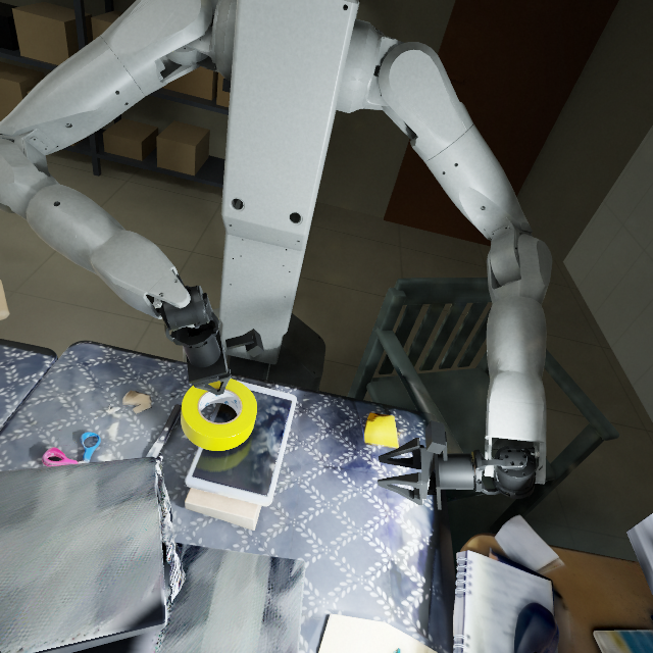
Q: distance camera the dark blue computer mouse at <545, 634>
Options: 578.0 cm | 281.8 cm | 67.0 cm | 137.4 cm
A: 67.0 cm
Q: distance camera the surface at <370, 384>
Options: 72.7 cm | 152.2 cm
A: 152.2 cm
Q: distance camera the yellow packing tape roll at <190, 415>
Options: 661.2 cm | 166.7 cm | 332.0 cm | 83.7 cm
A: 83.7 cm
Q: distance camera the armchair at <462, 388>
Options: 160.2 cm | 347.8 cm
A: 160.2 cm
